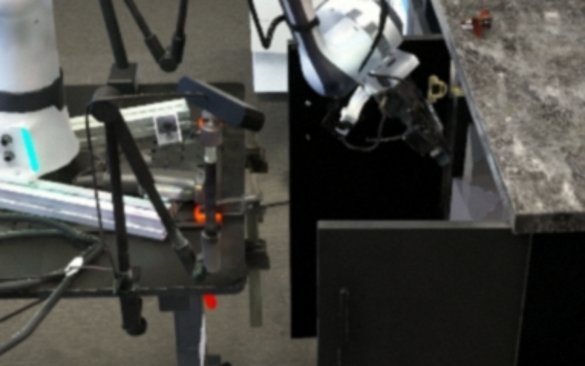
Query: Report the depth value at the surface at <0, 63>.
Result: Roughly 1.74 metres.
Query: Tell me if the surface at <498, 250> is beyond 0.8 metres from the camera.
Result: Yep.
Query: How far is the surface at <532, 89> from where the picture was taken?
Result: Roughly 1.94 metres.
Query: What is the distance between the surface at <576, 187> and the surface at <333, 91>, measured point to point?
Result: Roughly 0.43 metres.
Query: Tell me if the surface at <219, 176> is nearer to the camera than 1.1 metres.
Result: Nope.
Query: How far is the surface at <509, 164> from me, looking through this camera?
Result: Roughly 1.75 metres.
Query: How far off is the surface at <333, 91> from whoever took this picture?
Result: Roughly 1.90 metres.
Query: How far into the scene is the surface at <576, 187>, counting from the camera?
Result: Roughly 1.70 metres.
